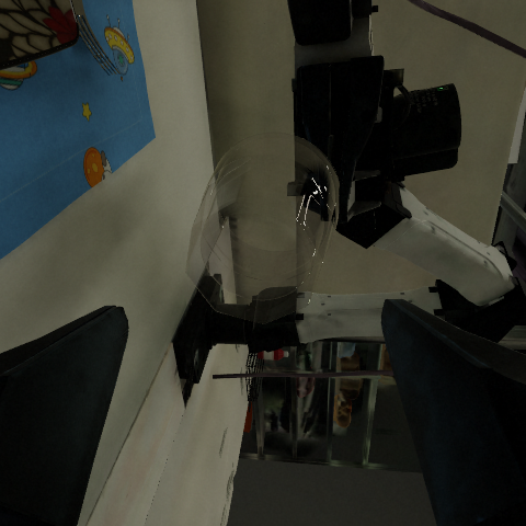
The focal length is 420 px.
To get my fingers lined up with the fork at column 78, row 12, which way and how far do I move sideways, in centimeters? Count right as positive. -13.6
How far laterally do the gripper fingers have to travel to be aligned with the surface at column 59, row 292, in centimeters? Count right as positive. -14.5
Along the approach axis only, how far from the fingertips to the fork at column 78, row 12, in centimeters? 26.9
